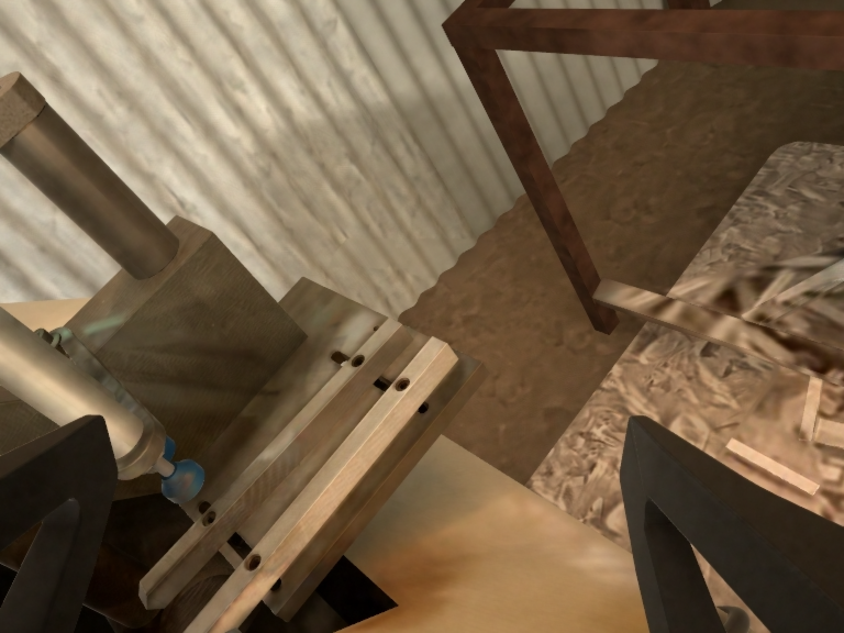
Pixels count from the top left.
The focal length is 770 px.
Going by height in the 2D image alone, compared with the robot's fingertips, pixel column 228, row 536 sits lower.
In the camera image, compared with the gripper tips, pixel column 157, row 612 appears lower.
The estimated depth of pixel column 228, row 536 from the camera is 0.534 m.
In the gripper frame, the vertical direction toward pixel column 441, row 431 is down.
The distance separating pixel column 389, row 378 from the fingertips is 0.430 m.
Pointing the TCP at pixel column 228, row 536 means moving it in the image down.
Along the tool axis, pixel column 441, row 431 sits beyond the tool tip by 0.309 m.
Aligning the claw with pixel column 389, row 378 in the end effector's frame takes 0.014 m to the left and 0.237 m down.
